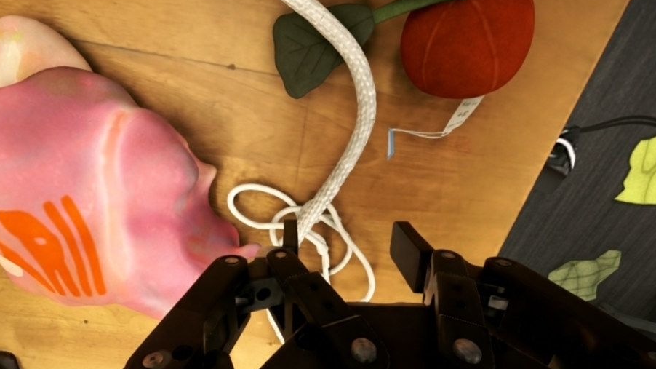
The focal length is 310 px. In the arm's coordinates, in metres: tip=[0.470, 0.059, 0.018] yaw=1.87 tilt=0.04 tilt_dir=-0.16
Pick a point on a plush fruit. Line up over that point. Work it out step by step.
Plush fruit: at (459, 53)
Going straight down, the gripper lands at: (329, 187)
Error right in the picture ≈ 0.070 m
Error up in the picture ≈ 0.094 m
Picture right, in the arm's axes = (cos(yaw), sin(yaw)) = (cos(1.87), sin(1.87)) = (-0.295, 0.956)
Picture up, in the arm's axes = (-sin(yaw), cos(yaw)) = (-0.956, -0.295)
Move = error right · picture right + error up · picture up = 0.070 · (-0.295, 0.956) + 0.094 · (-0.956, -0.295) = (-0.111, 0.039) m
Goal = tip + move = (0.470, 0.059) + (-0.111, 0.039) = (0.359, 0.098) m
Distance to move = √((-0.111)² + 0.039²) = 0.118 m
Already lined up (within 0.02 m)? 0.118 ≥ 0.02, so no
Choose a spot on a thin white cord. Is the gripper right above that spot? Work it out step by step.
Thin white cord: at (322, 243)
Going straight down, the gripper lands at: (329, 187)
Error right in the picture ≈ 0.000 m
Error up in the picture ≈ -0.066 m
Picture right, in the arm's axes = (cos(yaw), sin(yaw)) = (cos(1.87), sin(1.87)) = (-0.295, 0.956)
Picture up, in the arm's axes = (-sin(yaw), cos(yaw)) = (-0.956, -0.295)
Move = error right · picture right + error up · picture up = 0.000 · (-0.295, 0.956) + (-0.066) · (-0.956, -0.295) = (0.063, 0.019) m
Goal = tip + move = (0.470, 0.059) + (0.063, 0.019) = (0.533, 0.078) m
Distance to move = √(0.063² + 0.019²) = 0.066 m
Lined up (within 0.02 m)? 0.066 ≥ 0.02, so no
